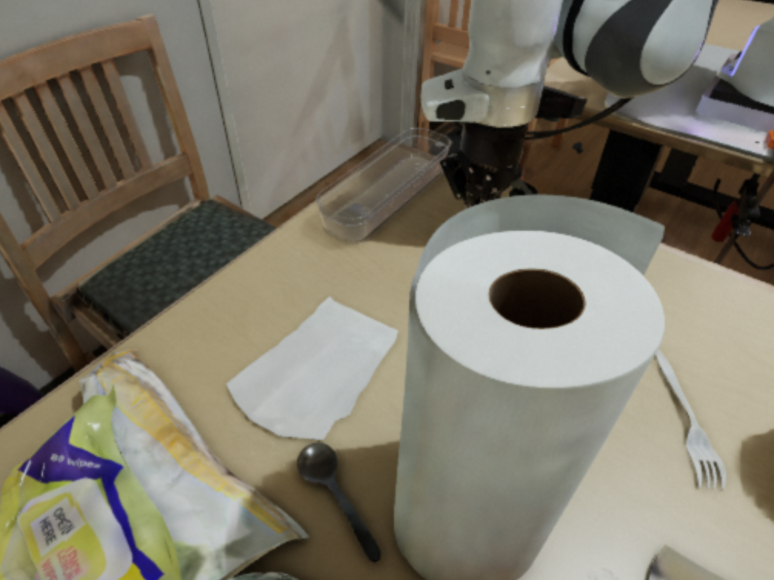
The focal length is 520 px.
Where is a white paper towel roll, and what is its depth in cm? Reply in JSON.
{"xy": [487, 428], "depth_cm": 24.7}
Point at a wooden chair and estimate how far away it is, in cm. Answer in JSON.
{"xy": [23, 260], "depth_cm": 103.1}
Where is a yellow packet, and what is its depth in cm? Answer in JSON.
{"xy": [76, 543], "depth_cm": 39.8}
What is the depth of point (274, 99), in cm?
173.5
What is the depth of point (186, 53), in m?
1.25
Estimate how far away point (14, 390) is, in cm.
111.7
